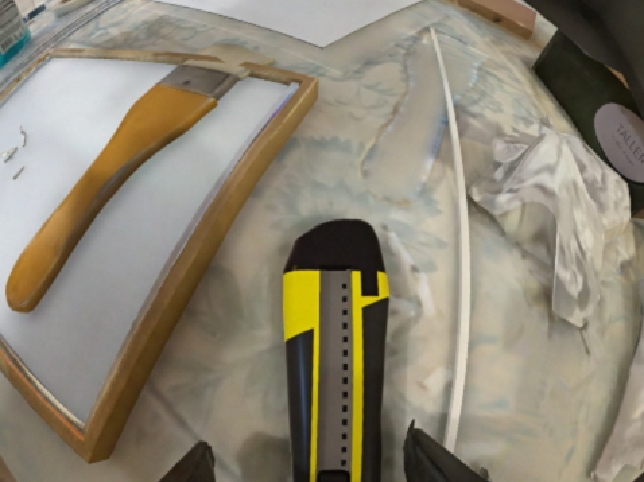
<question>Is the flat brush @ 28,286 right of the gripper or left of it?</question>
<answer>Left.</answer>
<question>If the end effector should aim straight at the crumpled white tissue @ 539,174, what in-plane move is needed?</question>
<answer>Right 9.1 centimetres, up 8.6 centimetres.</answer>
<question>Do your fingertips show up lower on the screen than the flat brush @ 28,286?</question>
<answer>Yes.</answer>
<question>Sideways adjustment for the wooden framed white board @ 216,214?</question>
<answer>Left 3.5 centimetres.</answer>
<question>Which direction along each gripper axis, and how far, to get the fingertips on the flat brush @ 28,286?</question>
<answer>Left 12.7 centimetres, up 3.9 centimetres, forward 3.5 centimetres.</answer>
